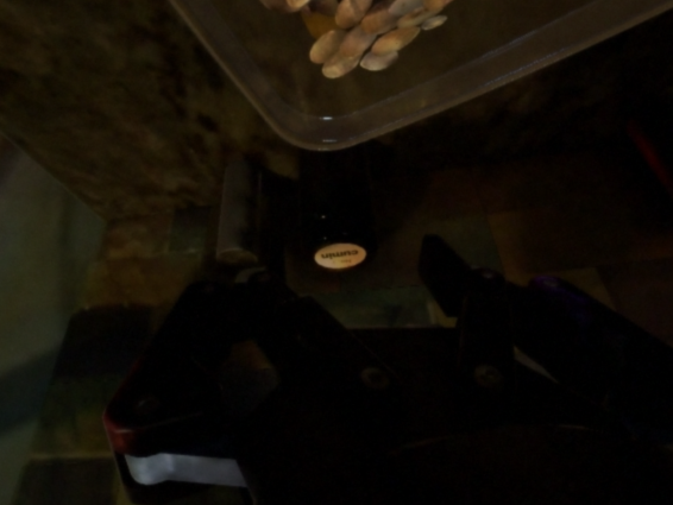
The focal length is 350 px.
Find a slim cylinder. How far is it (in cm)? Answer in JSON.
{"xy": [239, 225], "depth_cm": 23.2}
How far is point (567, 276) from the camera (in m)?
0.22
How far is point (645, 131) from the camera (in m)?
0.22
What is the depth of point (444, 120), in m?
0.23
